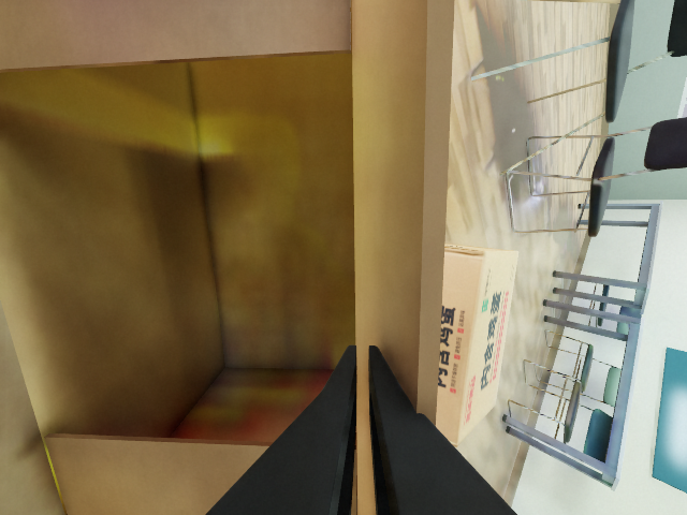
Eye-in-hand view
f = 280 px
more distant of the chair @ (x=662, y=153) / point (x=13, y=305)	The chair @ (x=662, y=153).
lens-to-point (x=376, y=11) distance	8.8 cm.
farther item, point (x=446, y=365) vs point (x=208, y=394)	Point (x=446, y=365).
